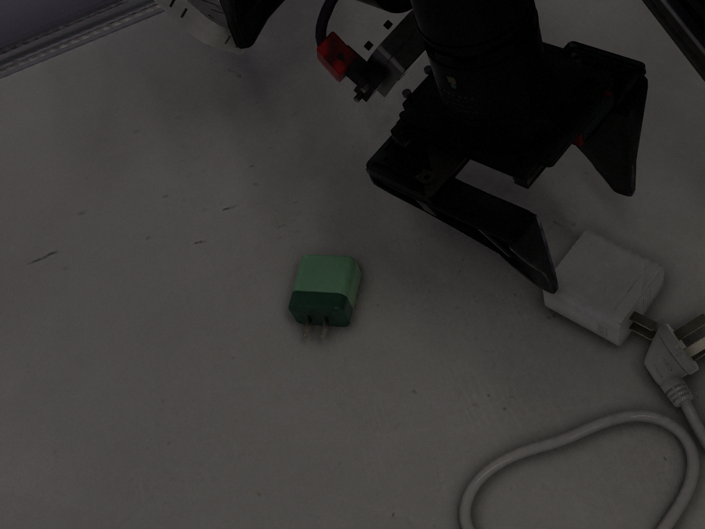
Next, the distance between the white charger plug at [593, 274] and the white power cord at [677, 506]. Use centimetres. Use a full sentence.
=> The Euclidean distance from the white charger plug at [593, 274] to the white power cord at [677, 506] measures 14.9 cm.
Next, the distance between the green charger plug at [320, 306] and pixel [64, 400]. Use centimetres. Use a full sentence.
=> The Euclidean distance from the green charger plug at [320, 306] to pixel [64, 400] measures 20.7 cm.
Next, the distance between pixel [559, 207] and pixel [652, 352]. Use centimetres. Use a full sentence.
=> The Euclidean distance from pixel [559, 207] to pixel [652, 352] measures 14.0 cm.
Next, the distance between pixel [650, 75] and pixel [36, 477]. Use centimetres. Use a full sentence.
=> The Euclidean distance from pixel [650, 75] to pixel [36, 477] measures 54.1 cm.
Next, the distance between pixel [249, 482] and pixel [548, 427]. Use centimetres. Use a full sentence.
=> The Euclidean distance from pixel [249, 482] to pixel [548, 427] measures 19.6 cm.
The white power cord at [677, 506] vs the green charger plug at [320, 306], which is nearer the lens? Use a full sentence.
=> In the comparison between the white power cord at [677, 506] and the green charger plug at [320, 306], the closer to the camera is the white power cord.
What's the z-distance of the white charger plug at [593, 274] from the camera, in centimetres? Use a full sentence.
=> The white charger plug at [593, 274] is at a depth of 57.4 cm.
